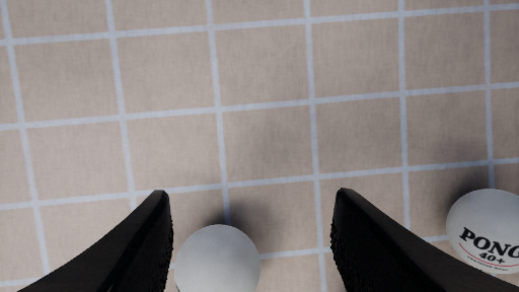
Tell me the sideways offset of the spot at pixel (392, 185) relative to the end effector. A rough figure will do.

Something like 8 centimetres to the right.

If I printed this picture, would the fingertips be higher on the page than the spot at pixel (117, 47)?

No.

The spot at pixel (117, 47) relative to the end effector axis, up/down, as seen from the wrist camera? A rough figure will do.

Go 4 centimetres up.

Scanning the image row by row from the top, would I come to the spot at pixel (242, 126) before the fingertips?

Yes.

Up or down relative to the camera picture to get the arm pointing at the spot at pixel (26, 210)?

Camera frame says down.

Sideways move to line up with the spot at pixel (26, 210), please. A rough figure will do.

11 centimetres to the left, roughly.

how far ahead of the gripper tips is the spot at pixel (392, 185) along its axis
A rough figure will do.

5 centimetres in the pointing direction.

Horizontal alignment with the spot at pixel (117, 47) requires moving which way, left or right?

Left, no doubt.

